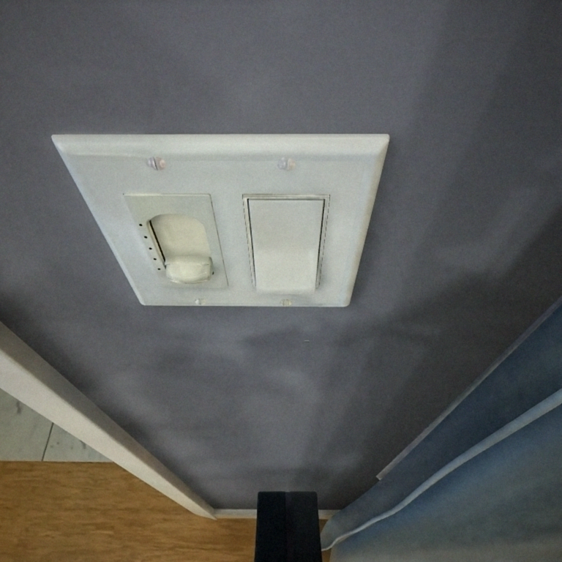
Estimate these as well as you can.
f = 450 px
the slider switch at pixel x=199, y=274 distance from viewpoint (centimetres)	20.6
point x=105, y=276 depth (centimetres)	22.8
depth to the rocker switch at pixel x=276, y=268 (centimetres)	20.7
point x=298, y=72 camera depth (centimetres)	13.3
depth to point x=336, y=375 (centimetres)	34.2
